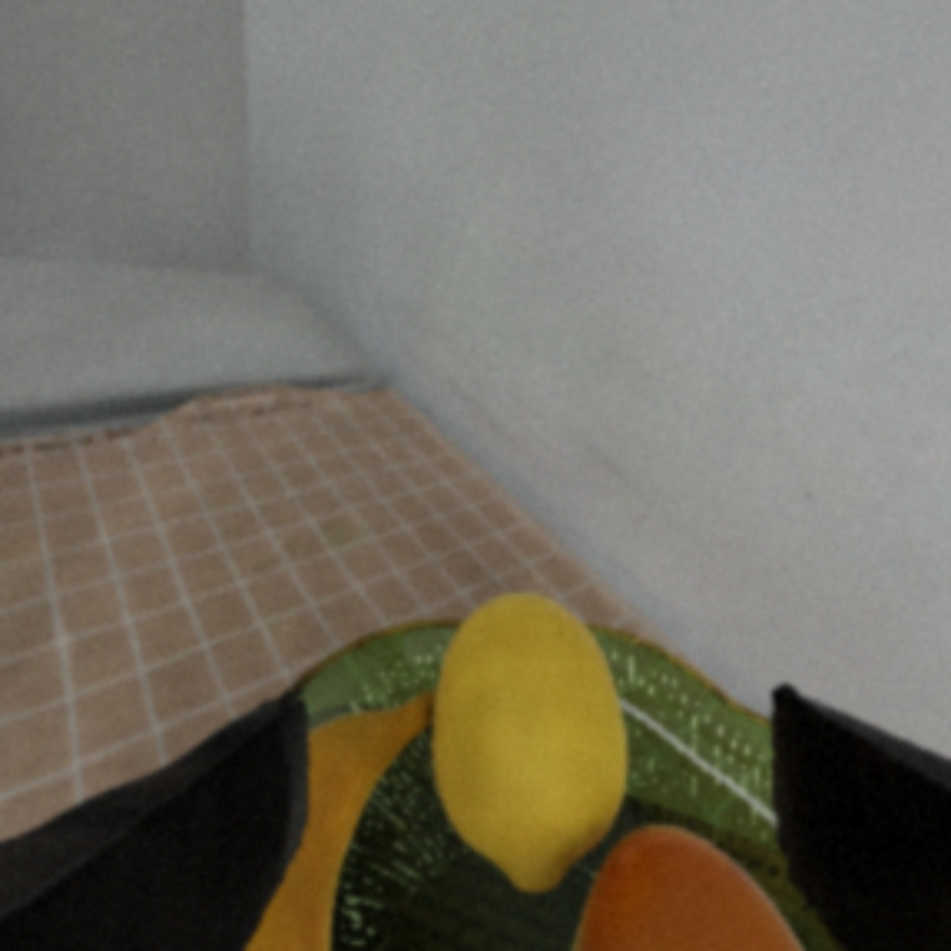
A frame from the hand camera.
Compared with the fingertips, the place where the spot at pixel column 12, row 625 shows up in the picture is higher.
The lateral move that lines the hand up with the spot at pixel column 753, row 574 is 19 centimetres right.
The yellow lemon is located 8 centimetres from the end effector's fingertips.
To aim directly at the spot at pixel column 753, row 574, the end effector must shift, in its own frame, down.
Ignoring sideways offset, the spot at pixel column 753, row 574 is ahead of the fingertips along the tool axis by 35 centimetres.
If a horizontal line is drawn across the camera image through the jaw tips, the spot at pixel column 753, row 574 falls above it.
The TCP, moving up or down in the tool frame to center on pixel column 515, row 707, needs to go 3 centimetres down.
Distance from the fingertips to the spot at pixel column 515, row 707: 8 centimetres.
